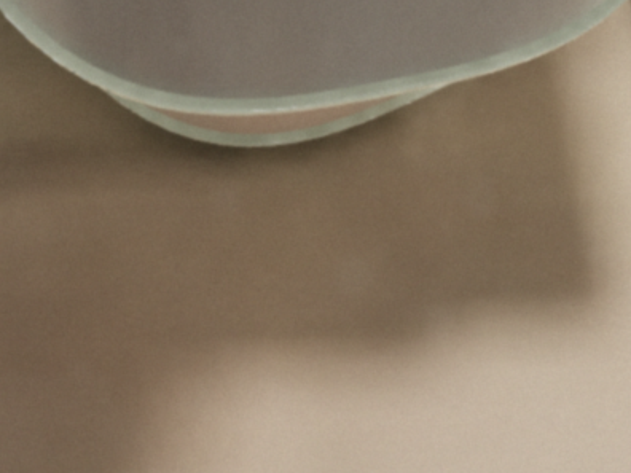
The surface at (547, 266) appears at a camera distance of 20.7 centimeters.
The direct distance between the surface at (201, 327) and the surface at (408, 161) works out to 4.1 centimeters.
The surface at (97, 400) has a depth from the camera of 19.7 centimeters.
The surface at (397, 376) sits 20.1 centimeters from the camera.
